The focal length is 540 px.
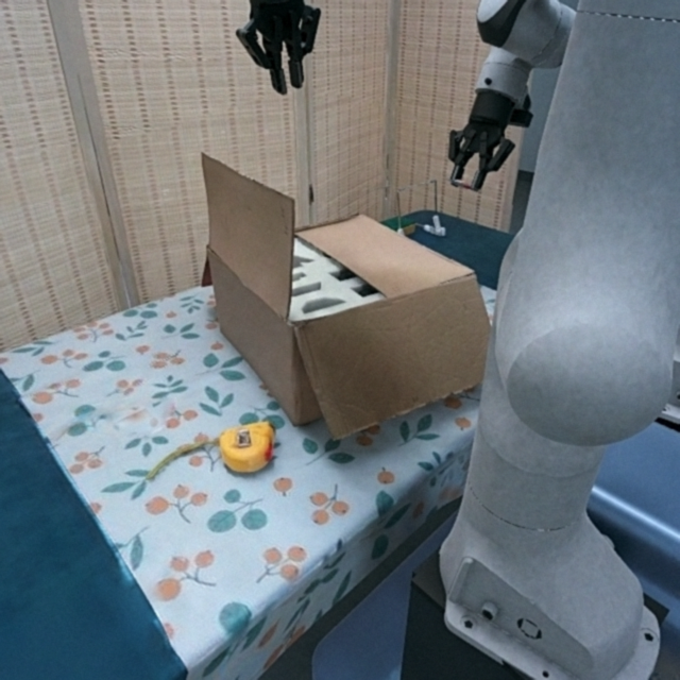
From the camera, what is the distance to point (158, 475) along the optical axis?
723 mm

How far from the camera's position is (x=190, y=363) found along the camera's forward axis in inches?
37.34

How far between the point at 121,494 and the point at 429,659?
432 mm

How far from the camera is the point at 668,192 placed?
0.310 meters

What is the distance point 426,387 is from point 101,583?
0.471 meters

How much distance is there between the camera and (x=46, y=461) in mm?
746

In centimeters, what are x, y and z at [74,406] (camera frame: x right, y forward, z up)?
(-41.5, 84.6, -10.4)

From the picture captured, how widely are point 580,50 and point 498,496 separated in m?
0.348

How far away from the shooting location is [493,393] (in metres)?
0.481

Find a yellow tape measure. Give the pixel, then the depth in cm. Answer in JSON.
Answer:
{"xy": [255, 441], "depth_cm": 72.9}

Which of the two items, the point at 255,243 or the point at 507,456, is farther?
the point at 255,243

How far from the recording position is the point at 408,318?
2.561 feet

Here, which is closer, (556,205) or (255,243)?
(556,205)

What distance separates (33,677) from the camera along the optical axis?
1.663 feet

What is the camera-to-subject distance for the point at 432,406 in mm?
849

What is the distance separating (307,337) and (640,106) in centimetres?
48.2

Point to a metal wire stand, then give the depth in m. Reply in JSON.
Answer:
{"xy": [441, 233], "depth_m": 1.464}

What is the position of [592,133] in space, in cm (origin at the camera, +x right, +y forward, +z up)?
(14.8, 31.6, 12.1)

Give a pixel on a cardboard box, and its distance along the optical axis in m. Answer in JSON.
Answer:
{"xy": [343, 383], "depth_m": 0.724}

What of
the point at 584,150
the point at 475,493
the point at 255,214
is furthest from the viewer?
the point at 255,214
